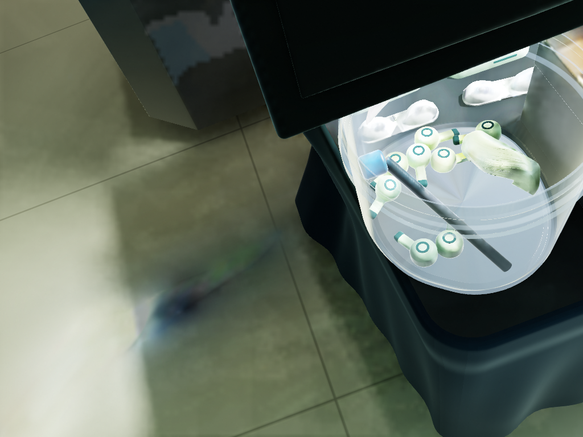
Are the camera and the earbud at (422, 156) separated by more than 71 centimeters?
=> no
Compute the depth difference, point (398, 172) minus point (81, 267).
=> approx. -44.1 centimeters
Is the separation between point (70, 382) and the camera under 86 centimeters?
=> yes
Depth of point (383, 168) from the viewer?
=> approx. 27.2 centimeters
